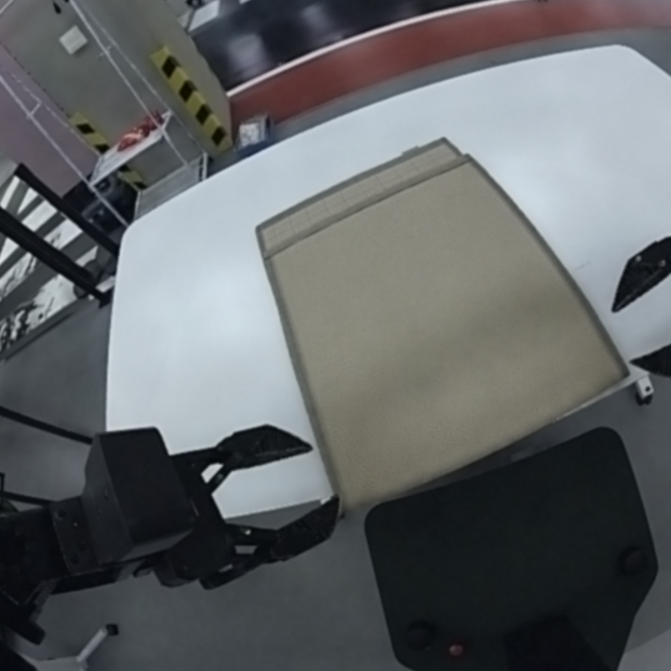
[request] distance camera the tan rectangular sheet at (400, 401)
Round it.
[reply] 39 cm or so.
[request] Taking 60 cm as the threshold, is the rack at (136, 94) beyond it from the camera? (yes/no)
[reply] Yes.
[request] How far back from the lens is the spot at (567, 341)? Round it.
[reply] Somewhere near 35 cm.
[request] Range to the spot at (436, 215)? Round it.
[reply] 47 cm from the camera.
